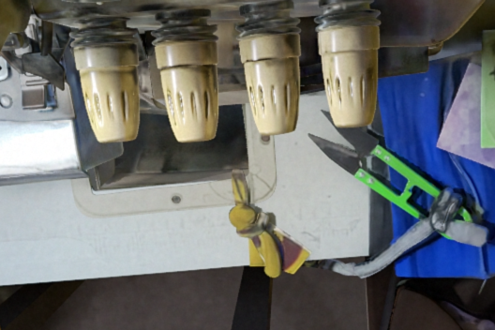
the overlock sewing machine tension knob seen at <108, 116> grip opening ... 1.9 centimeters
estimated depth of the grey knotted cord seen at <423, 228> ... 40.4 centimeters
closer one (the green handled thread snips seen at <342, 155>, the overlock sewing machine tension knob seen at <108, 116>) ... the overlock sewing machine tension knob
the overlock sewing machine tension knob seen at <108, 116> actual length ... 3.4 centimeters
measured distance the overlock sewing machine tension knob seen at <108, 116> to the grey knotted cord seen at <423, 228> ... 23.5 centimeters
